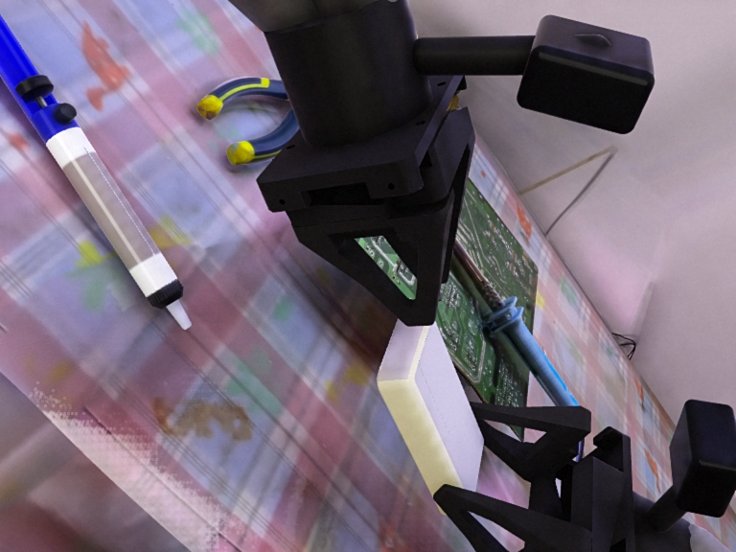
The Euclidean distance from the spot at pixel (200, 34) to the soldering iron at (502, 317) measures 32.5 cm.
The spot at pixel (200, 34) has a depth from the camera of 47.1 cm.
The camera is separated from the soldering iron at (502, 317) by 52.6 cm.
The spot at pixel (410, 344) lies at a distance from the spot at pixel (484, 237) of about 29.9 cm.
In camera coordinates, the spot at pixel (484, 237) has a depth of 60.3 cm.
From the viewpoint of this photo, the spot at pixel (410, 344) is 32.6 cm away.
